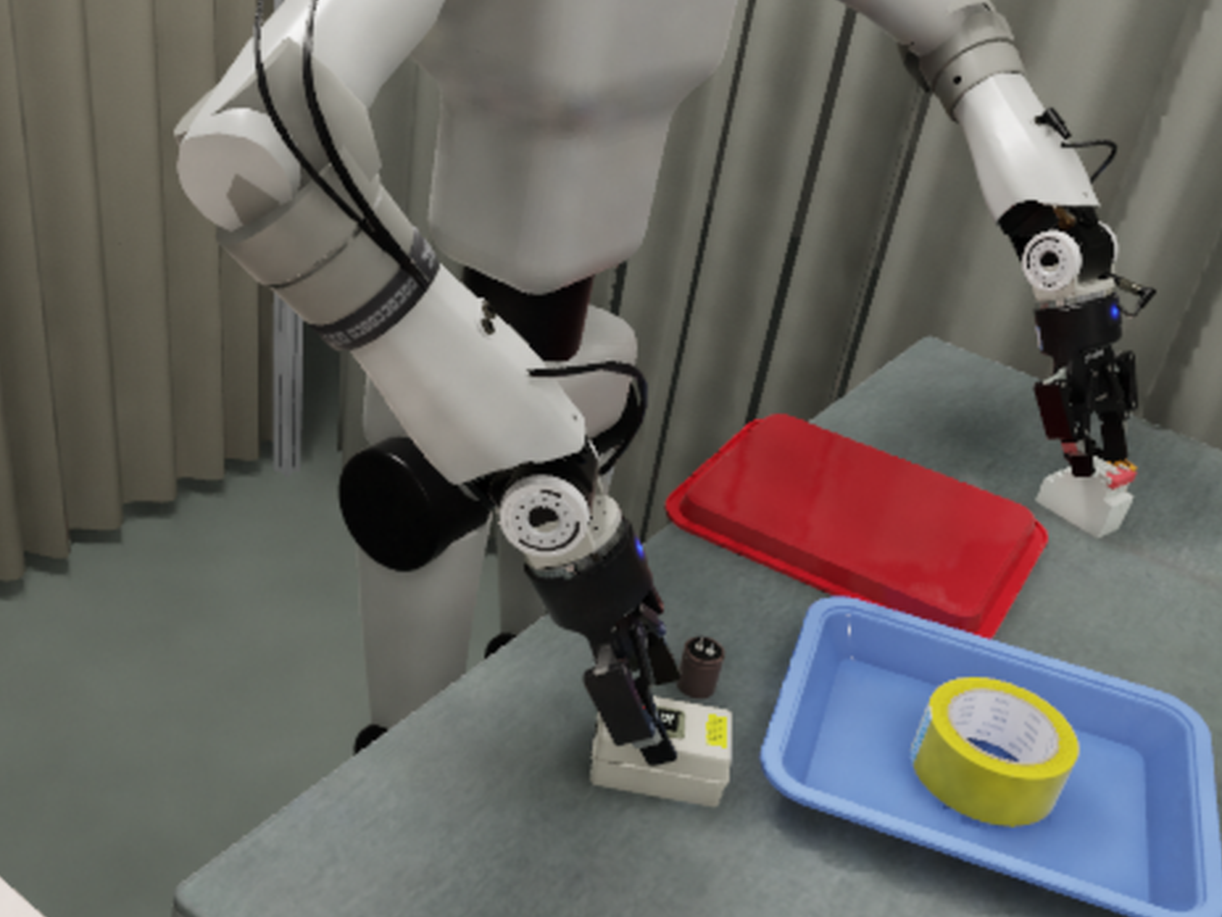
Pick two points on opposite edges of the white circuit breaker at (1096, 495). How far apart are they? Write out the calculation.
Real size ≈ 7.6 cm
Opposite edges: (1054, 474), (1126, 510)
Apparent size = √((1126 − 1054)² + (510 − 474)²) = 80 px
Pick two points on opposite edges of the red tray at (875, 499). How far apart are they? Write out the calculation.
Real size ≈ 31.6 cm
Opposite edges: (703, 464), (1021, 586)
Apparent size = √((1021 − 703)² + (586 − 464)²) = 341 px
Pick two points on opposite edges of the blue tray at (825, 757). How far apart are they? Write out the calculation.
Real size ≈ 32.2 cm
Opposite edges: (782, 683), (1218, 828)
Apparent size = √((1218 − 782)² + (828 − 683)²) = 459 px
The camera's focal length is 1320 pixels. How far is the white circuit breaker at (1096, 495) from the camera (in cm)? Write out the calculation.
Distance = focal length × real size ÷ apparent size = 1320 × 7.6 ÷ 80 = 125.4 cm
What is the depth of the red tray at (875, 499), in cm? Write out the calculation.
Distance = focal length × real size ÷ apparent size = 1320 × 31.6 ÷ 341 = 122.3 cm
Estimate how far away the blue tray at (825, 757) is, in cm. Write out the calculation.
Distance = focal length × real size ÷ apparent size = 1320 × 32.2 ÷ 459 = 92.6 cm
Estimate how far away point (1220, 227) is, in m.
1.481
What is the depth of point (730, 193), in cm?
179.1
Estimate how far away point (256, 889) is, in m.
0.852
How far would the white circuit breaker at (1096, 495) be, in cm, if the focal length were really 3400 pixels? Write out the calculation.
Distance = focal length × real size ÷ apparent size = 3400 × 7.6 ÷ 80 = 323.0 cm
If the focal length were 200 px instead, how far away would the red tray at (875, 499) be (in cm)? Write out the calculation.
Distance = focal length × real size ÷ apparent size = 200 × 31.6 ÷ 341 = 18.5 cm
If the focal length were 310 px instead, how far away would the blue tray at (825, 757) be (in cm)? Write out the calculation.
Distance = focal length × real size ÷ apparent size = 310 × 32.2 ÷ 459 = 21.7 cm
